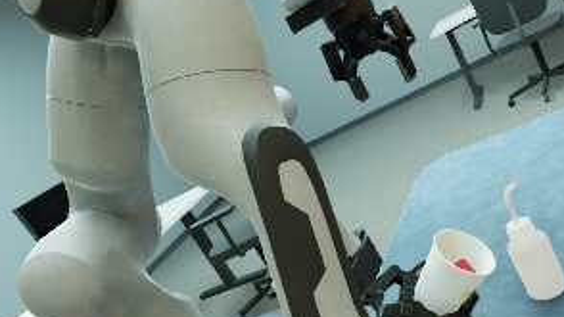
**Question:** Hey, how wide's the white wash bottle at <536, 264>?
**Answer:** About 2.0 inches

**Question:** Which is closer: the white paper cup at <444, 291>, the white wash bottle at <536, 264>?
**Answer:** The white paper cup

